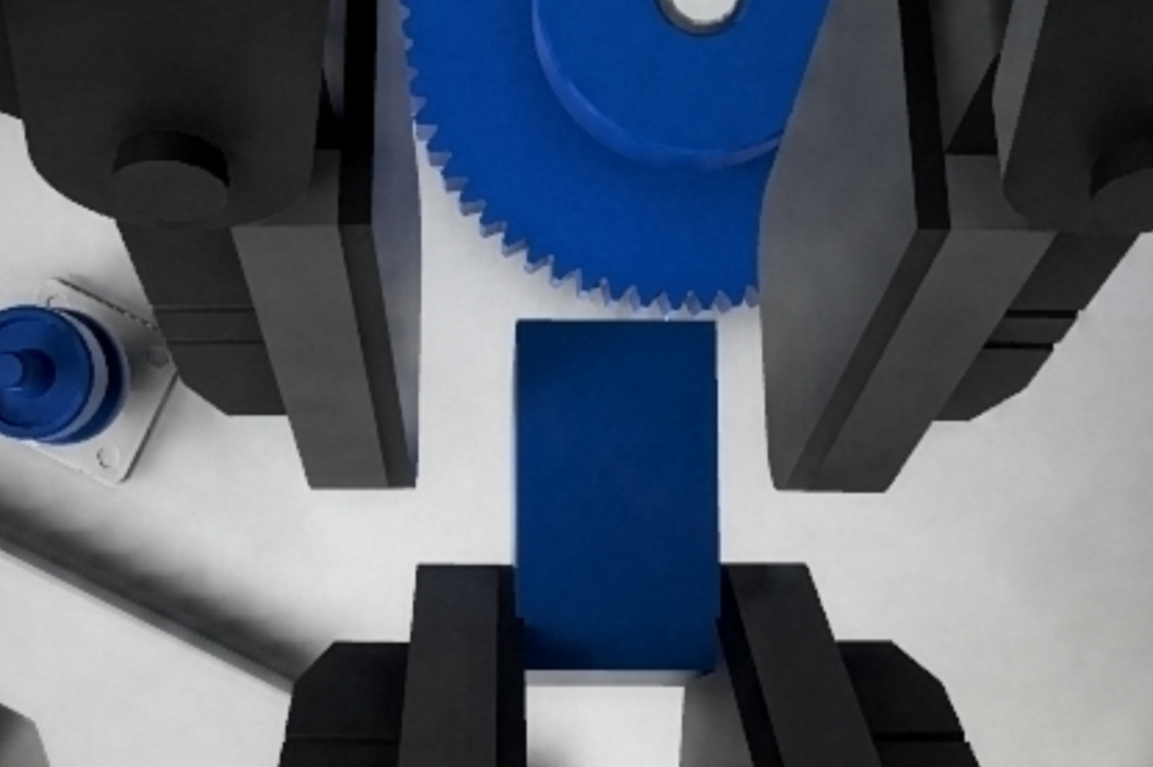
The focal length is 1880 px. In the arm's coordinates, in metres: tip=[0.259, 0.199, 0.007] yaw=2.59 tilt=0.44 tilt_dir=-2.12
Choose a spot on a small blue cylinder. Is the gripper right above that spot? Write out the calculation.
Small blue cylinder: pixel (31, 391)
Spot straight below the gripper: (551, 624)
Error right in the picture: about -0.052 m
Error up in the picture: about 0.025 m
Picture right, in the arm's axes = (cos(yaw), sin(yaw)) = (cos(2.59), sin(2.59)) = (-0.852, 0.524)
Picture up, in the arm's axes = (-sin(yaw), cos(yaw)) = (-0.524, -0.852)
Move = error right * picture right + error up * picture up = -0.052 * (-0.852, 0.524) + 0.025 * (-0.524, -0.852) = (0.031, -0.049) m
Goal = tip + move = (0.259, 0.199) + (0.031, -0.049) = (0.290, 0.150) m
Distance to move = sqrt(0.031^2 + (-0.049)^2) = 0.058 m
Lined up (within 0.02 m)? 0.058 >= 0.02, so no
